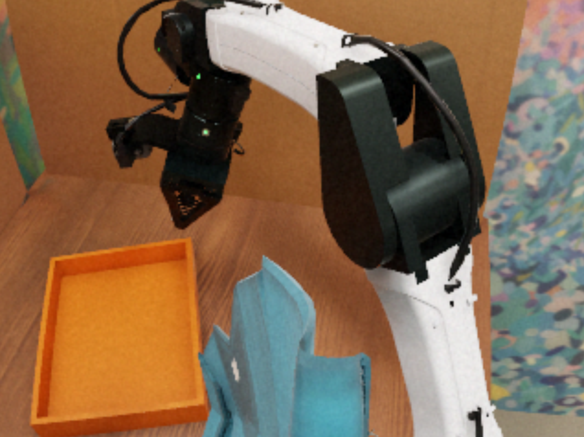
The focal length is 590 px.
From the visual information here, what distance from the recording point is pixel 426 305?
0.38 m

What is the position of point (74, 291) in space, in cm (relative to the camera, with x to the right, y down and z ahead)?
(-32.2, 10.3, 83.4)

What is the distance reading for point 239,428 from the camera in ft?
1.22

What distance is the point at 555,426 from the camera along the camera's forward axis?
4.624 ft

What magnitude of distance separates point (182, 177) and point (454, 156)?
1.009 feet

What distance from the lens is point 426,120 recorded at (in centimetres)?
39.0

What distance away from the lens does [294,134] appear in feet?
2.92

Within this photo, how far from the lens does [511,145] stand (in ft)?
3.08

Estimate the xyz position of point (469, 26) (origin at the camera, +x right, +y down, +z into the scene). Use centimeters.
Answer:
(22.6, -25.2, 72.1)

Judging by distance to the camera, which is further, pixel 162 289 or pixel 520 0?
pixel 162 289

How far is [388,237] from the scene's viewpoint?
1.131 feet

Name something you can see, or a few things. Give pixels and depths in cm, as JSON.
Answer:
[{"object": "box", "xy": [131, 335], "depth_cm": 77.2}]

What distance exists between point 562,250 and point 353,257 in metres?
0.83

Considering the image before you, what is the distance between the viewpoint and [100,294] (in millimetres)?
828

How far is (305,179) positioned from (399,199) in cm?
58.9

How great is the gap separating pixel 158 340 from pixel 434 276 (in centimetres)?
49.2
